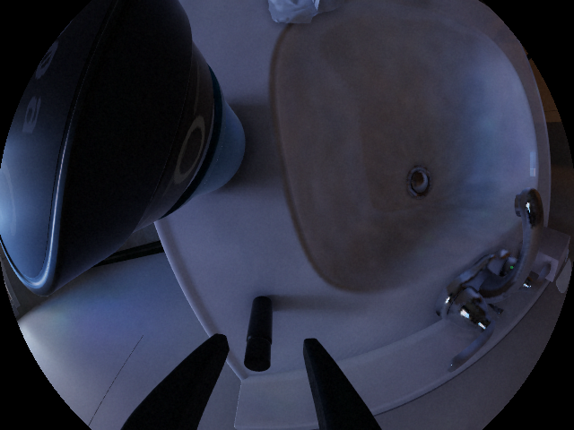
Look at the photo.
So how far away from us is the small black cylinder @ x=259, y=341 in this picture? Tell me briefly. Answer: Looks like 10.3 centimeters.
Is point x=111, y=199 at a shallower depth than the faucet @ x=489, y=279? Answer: Yes.
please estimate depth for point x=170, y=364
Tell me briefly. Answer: Roughly 22.5 centimeters.
